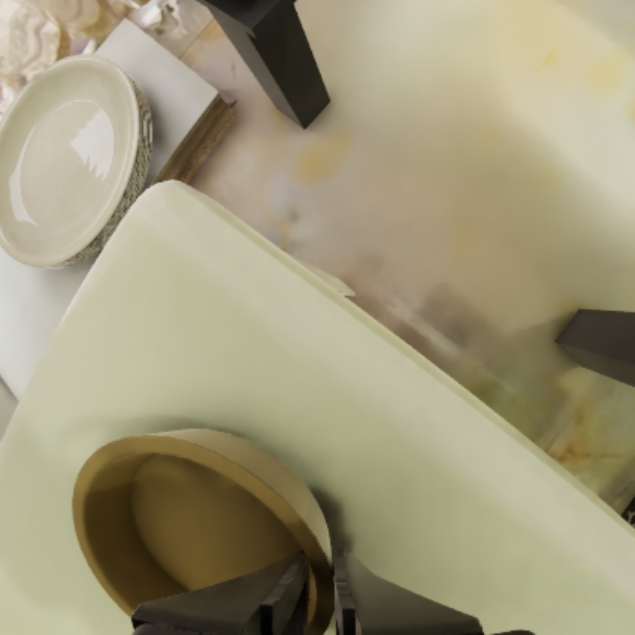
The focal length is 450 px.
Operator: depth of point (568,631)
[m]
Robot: 0.144 metres
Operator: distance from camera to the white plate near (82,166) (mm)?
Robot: 548 millimetres
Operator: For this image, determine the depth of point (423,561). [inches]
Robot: 6.1 inches
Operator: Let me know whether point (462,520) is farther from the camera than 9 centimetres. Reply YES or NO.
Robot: YES
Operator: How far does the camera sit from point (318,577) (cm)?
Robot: 12.0 centimetres
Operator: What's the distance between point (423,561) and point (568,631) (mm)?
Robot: 84 millimetres
